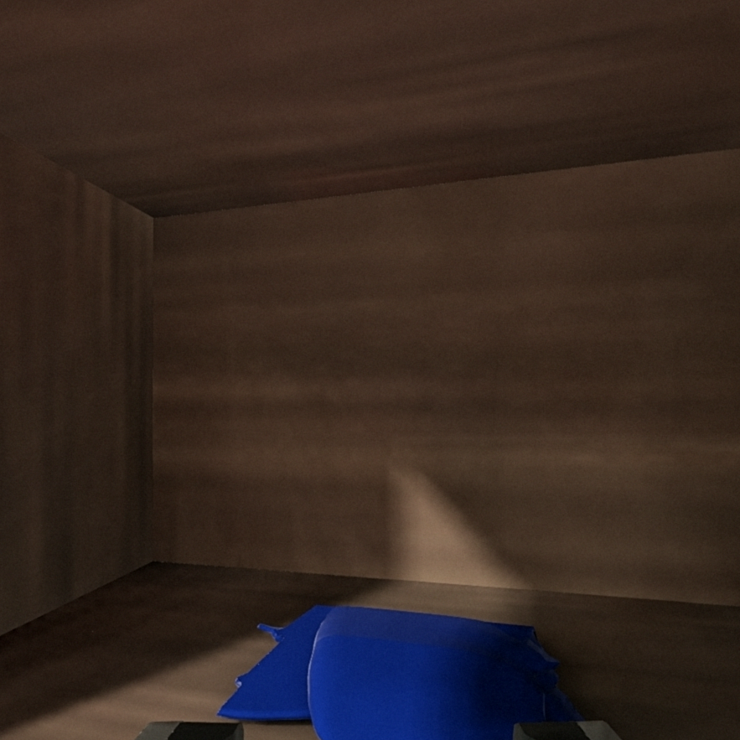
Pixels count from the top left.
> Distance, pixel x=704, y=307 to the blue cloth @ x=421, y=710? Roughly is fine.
33 centimeters
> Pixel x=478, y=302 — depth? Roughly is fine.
36 centimeters
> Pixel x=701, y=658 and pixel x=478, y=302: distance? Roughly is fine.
27 centimeters
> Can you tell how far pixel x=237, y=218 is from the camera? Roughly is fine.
42 centimeters
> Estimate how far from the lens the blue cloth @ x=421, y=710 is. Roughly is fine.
18 centimeters
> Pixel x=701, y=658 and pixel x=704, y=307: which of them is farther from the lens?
pixel x=704, y=307
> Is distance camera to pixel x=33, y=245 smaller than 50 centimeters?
yes
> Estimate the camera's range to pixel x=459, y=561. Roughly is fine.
35 centimeters
